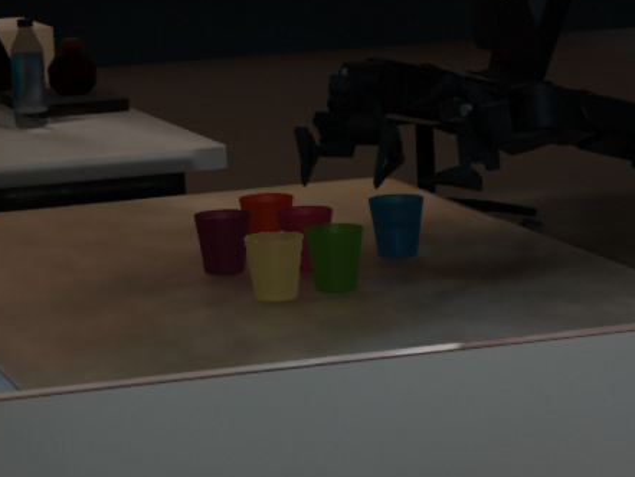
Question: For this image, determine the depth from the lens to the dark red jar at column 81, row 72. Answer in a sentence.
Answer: The range from the camera to the dark red jar at column 81, row 72 is 536 centimeters.

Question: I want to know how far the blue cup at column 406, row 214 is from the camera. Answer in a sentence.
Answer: From the lens, the blue cup at column 406, row 214 is about 368 centimeters away.

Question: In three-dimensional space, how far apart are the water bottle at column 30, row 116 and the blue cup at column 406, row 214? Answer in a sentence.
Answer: Going straight from the water bottle at column 30, row 116 to the blue cup at column 406, row 214 covers 156 centimeters.

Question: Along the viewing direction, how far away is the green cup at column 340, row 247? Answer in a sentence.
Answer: In this image, the depth of the green cup at column 340, row 247 is roughly 345 centimeters.

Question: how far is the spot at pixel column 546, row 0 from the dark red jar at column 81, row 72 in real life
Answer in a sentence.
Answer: The distance of the dark red jar at column 81, row 72 from the spot at pixel column 546, row 0 is about 174 centimeters.

